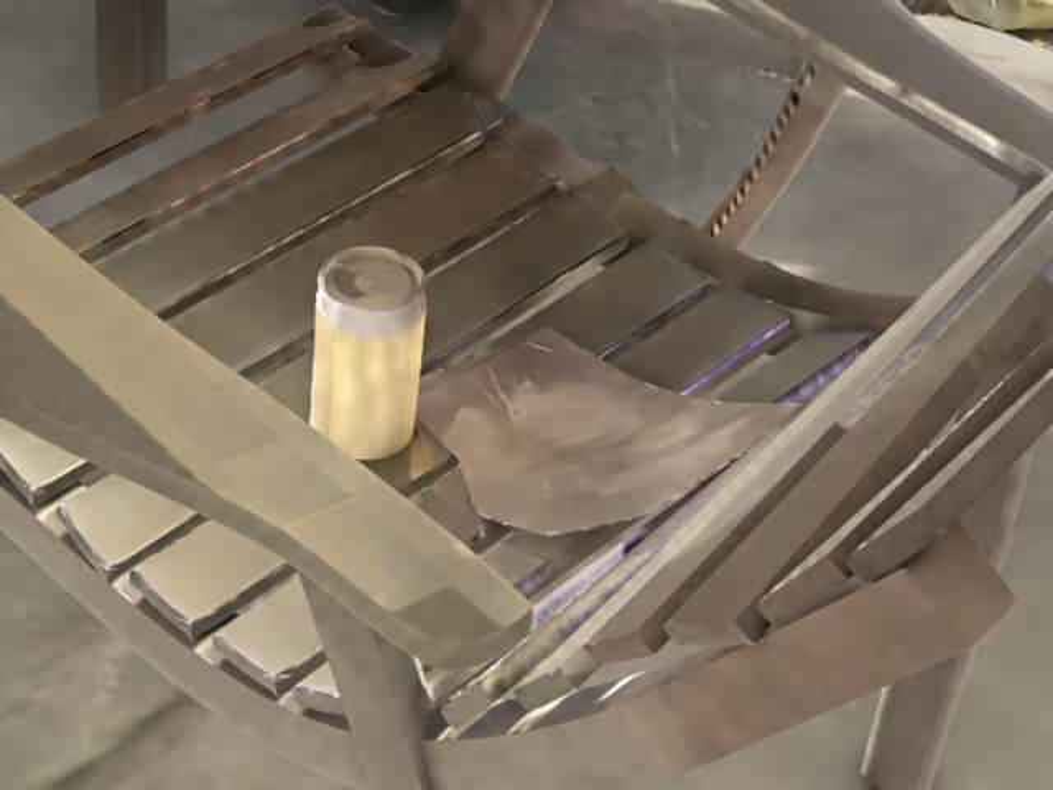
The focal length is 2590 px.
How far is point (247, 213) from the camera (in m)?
1.52
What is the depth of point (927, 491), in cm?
92.6
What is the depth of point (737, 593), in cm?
100.8
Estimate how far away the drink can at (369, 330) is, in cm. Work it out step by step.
Actual size ≈ 11.5 cm
Edges: (362, 458), (374, 247)
Apparent size = √((374 - 362)² + (458 - 247)²) = 211 px
Depth = focal length × actual size / apparent size = 2590 × 11.5 / 211 = 141.2 cm
